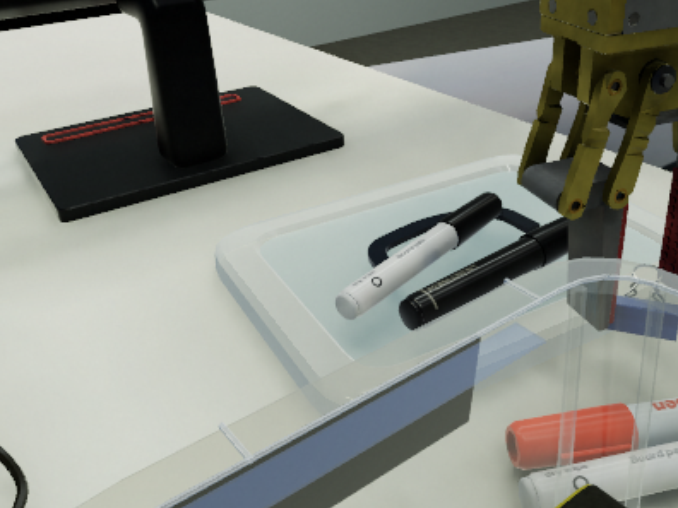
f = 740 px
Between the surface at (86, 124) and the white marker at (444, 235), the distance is 15.4 inches.
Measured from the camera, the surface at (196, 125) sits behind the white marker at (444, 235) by 5.6 inches.
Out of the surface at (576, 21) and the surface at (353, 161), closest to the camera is the surface at (576, 21).
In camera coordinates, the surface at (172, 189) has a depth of 21.4 inches.
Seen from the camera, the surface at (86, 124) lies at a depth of 25.9 inches.
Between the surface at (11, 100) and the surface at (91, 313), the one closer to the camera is the surface at (91, 313).
